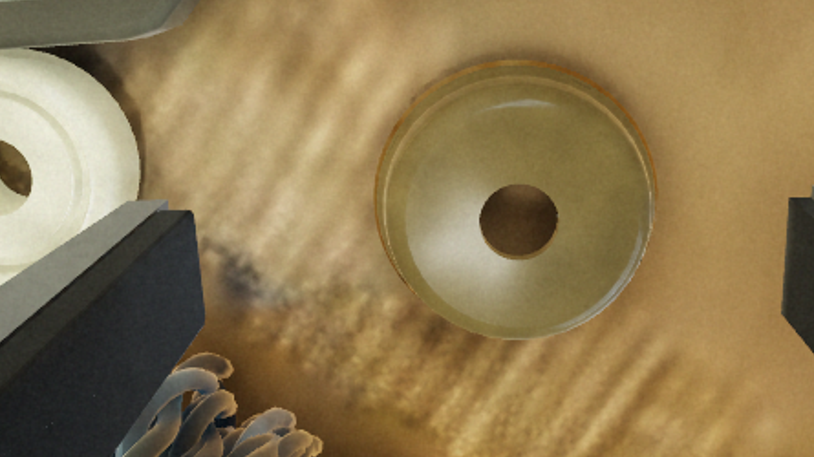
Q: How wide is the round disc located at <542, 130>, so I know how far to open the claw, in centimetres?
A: 4.1 cm
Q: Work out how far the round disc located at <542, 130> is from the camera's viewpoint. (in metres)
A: 0.111 m
